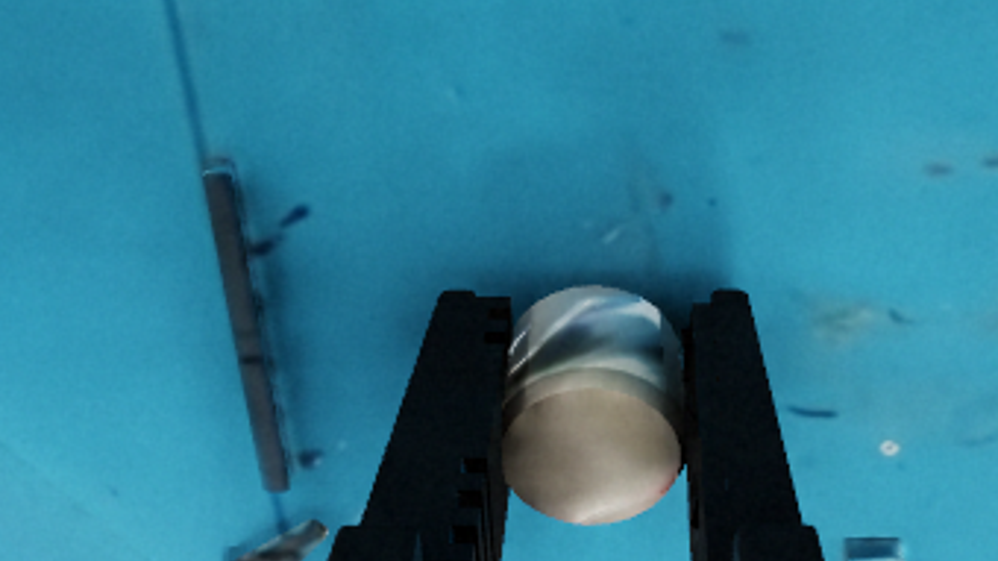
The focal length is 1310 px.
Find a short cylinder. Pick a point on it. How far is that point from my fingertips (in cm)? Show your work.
Where the fingertips would meet: pixel (594, 357), depth ≈ 13.6 cm
Short cylinder: pixel (609, 353), depth ≈ 12.2 cm
Forward = object depth − fingertip depth = 12.2 − 13.6 = -1.4 cm
Right of the fingertips ≈ 0.2 cm
Down from the fingertips ≈ -0.2 cm
Straight-line distance = √(forward² + right² + down²) = √((-1.4)² + 0.2² + (-0.2)²) = 1.4 cm
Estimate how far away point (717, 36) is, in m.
0.126
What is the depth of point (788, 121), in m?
0.130
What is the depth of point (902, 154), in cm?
13.2
